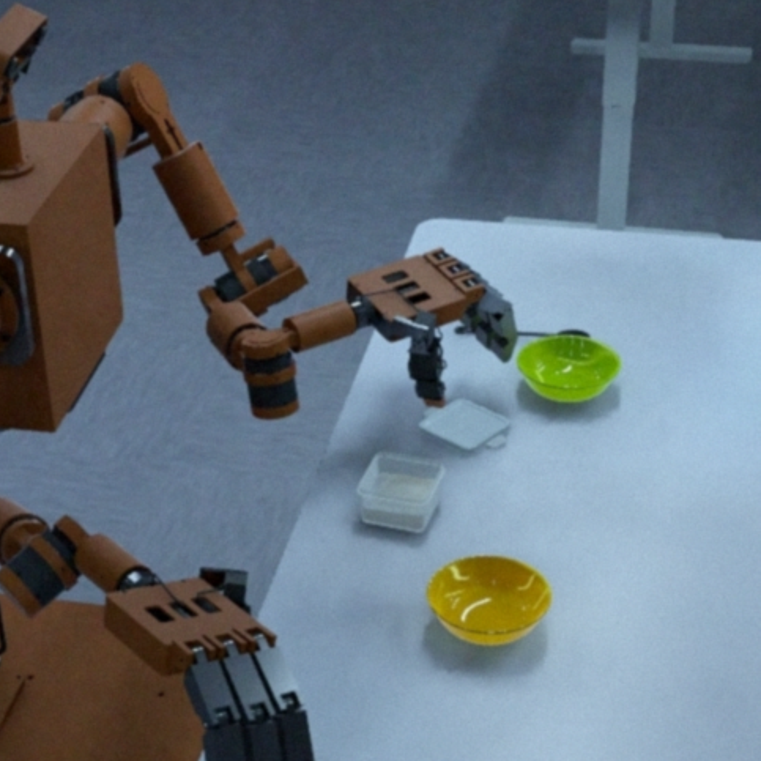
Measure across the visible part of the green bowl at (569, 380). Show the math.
Physical span ≈ 14.2 cm
Edges: (520, 368), (618, 368)
Apparent span = 618 − 520 = 98 px
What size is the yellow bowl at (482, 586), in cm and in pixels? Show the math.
Physical span ≈ 15.0 cm
Edges: (426, 600), (551, 600)
Apparent span = 551 − 426 = 125 px
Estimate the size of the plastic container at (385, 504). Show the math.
Physical span ≈ 10.9 cm
Edges: (359, 484), (439, 498)
Apparent span = √((439 − 359)² + (498 − 484)²) = 81 px
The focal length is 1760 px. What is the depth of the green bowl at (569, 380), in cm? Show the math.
Depth = focal length × physical span / apparent span = 1760 × 14.2 / 98 = 255.0 cm
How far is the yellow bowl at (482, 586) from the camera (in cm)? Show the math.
Depth = focal length × physical span / apparent span = 1760 × 15.0 / 125 = 211.2 cm
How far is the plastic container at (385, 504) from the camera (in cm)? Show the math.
Depth = focal length × physical span / apparent span = 1760 × 10.9 / 81 = 236.8 cm
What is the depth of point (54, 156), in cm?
223.6
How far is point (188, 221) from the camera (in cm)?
257.8
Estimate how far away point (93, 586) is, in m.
3.512
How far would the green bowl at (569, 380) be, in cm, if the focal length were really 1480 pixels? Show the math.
Depth = focal length × physical span / apparent span = 1480 × 14.2 / 98 = 214.4 cm
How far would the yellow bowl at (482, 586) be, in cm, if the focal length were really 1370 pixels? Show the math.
Depth = focal length × physical span / apparent span = 1370 × 15.0 / 125 = 164.4 cm
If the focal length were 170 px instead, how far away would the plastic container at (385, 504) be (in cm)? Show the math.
Depth = focal length × physical span / apparent span = 170 × 10.9 / 81 = 22.9 cm
